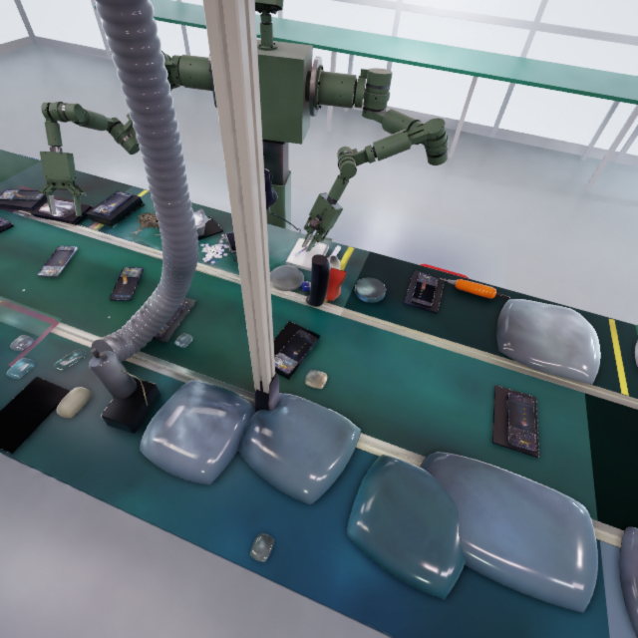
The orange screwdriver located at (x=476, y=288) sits 1.43 meters from the camera.
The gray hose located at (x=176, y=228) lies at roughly 0.87 meters from the camera.
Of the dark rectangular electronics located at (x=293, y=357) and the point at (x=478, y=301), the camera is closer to the dark rectangular electronics located at (x=293, y=357).
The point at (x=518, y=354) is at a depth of 1.25 meters.
